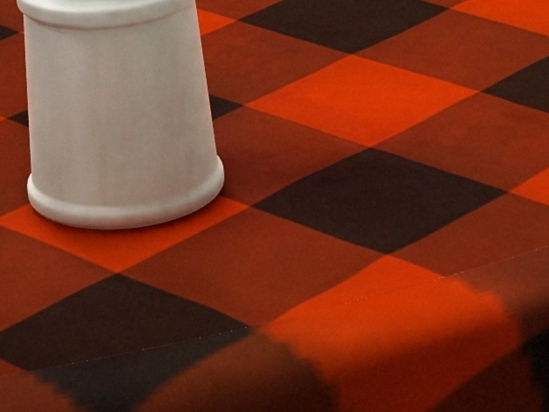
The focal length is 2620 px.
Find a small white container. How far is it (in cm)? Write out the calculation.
Position in the image: (162, 162)
Edges: (25, 58), (199, 35)
Apparent size = sqrt((199 - 25)**2 + (58 - 35)**2) = 176 px
Real size ~ 3.7 cm
Depth = focal length * real size / apparent size = 2620 * 3.7 / 176 = 55.1 cm
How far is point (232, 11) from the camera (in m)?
0.68
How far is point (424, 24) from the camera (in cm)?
67.0
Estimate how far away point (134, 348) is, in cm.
50.9
